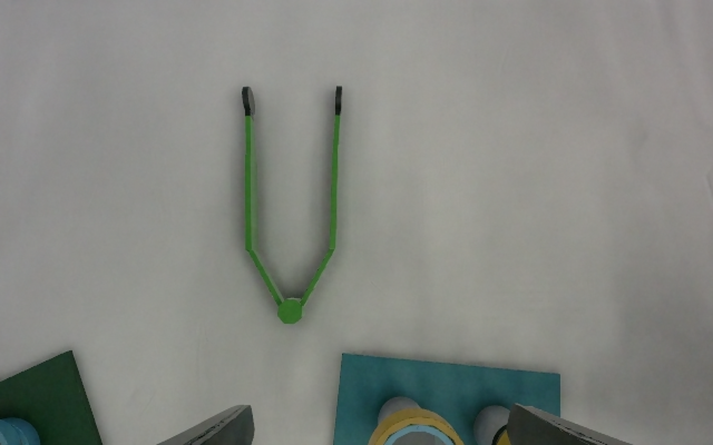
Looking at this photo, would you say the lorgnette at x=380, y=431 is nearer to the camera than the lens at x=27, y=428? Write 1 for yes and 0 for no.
1
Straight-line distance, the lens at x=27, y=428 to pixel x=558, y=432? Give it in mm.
292mm
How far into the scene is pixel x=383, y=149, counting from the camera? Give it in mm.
260mm
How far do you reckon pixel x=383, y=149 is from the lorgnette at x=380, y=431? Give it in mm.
180mm
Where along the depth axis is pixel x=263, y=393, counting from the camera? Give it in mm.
229mm
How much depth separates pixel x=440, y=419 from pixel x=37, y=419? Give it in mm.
53mm
